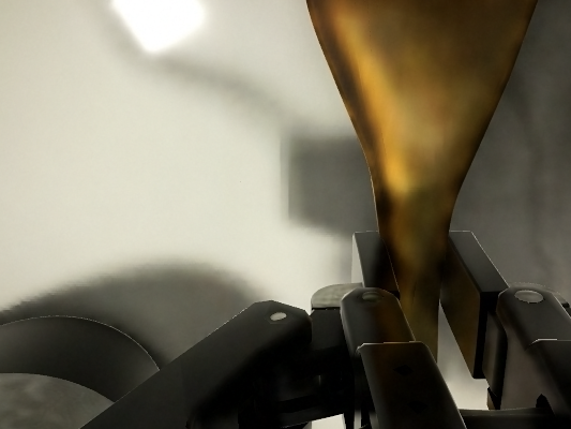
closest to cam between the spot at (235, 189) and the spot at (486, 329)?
spot at (486, 329)

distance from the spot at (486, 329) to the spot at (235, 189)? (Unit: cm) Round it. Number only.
9

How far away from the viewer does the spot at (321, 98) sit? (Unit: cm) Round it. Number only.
19

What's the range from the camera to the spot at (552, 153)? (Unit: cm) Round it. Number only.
19

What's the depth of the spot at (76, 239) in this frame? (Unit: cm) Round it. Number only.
21

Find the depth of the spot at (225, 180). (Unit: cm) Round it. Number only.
20

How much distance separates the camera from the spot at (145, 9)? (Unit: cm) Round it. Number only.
18

